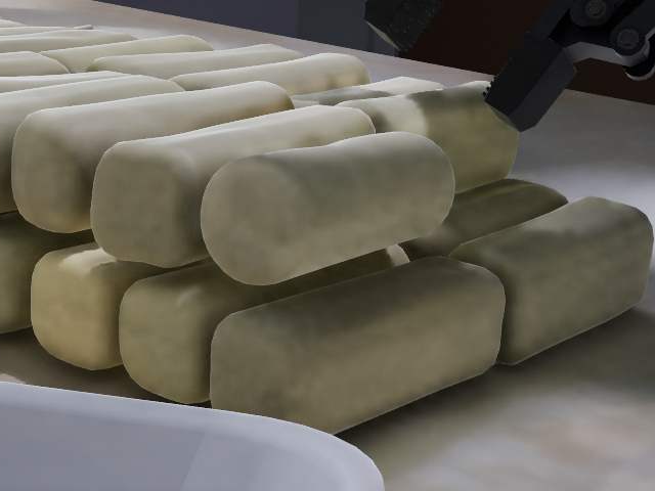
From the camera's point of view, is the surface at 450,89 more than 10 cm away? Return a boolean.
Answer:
True
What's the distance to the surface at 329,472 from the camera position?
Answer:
18.5 cm.
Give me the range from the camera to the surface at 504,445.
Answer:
26.9 cm.
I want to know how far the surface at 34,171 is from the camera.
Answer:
28.9 cm.
